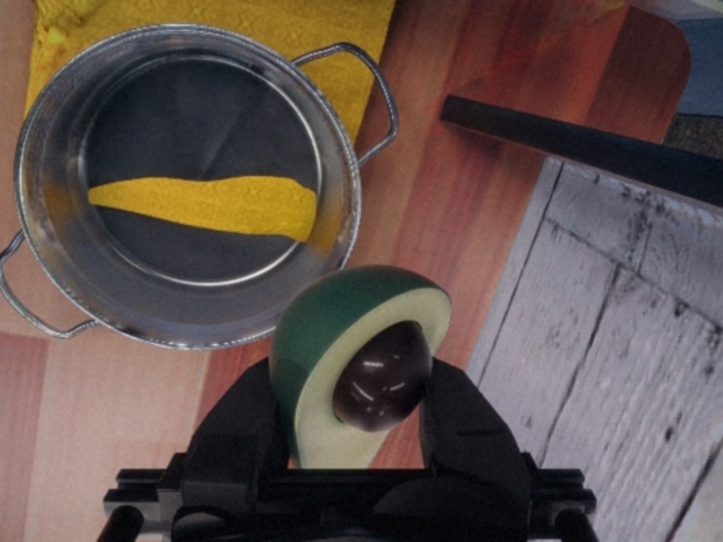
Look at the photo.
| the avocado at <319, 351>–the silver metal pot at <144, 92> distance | 11.2 cm |
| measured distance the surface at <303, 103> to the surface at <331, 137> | 2.3 cm |
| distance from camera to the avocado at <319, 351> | 13.2 cm |
